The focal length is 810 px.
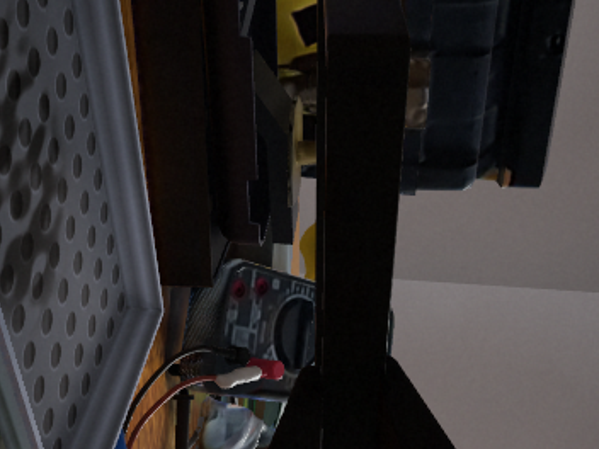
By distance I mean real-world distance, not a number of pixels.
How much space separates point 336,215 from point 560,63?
388 mm

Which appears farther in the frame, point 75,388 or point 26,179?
point 75,388

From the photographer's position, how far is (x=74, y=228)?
0.19 m

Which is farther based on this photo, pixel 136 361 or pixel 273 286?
pixel 273 286

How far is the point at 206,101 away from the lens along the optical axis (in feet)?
1.28

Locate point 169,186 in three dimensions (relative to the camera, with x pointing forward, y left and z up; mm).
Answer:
(402, 65, 19)

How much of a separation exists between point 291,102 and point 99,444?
0.27 meters

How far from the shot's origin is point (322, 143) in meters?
0.20

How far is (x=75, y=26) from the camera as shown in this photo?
0.18 meters

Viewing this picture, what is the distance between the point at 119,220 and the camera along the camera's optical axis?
0.22m

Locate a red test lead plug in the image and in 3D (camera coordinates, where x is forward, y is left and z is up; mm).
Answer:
(259,369), at (450, 22, -81)

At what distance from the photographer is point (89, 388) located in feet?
0.69

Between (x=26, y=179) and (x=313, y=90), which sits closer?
(x=26, y=179)

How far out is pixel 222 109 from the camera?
0.38 metres

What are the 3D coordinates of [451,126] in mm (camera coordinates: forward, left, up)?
(474, -90, 58)

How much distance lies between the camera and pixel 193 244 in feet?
1.37

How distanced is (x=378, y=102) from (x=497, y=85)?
15.51 inches

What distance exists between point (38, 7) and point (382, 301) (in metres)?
0.10
